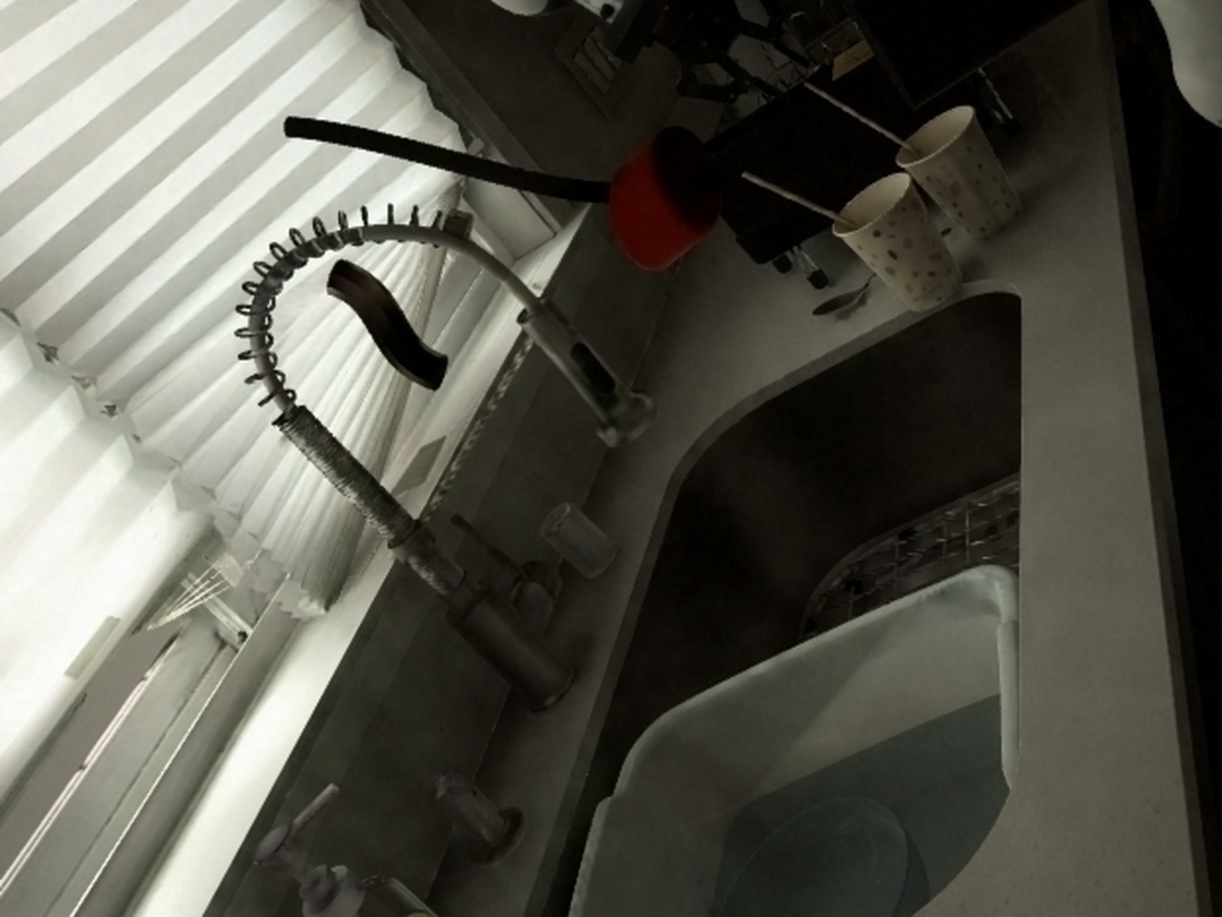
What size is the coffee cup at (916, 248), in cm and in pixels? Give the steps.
True size ≈ 12.9 cm
Edges: (861, 193), (956, 288)
Size in the image = √((956 − 861)² + (288 − 193)²) = 134 px
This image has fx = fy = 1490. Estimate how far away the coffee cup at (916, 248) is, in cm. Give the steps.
Distance = focal length × true size ÷ size in the image = 1490 × 12.9 ÷ 134 = 143.4 cm
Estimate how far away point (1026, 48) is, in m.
1.796
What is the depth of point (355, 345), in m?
1.421
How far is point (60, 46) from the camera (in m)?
1.289
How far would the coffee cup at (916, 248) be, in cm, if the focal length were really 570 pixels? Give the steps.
Distance = focal length × true size ÷ size in the image = 570 × 12.9 ÷ 134 = 54.9 cm
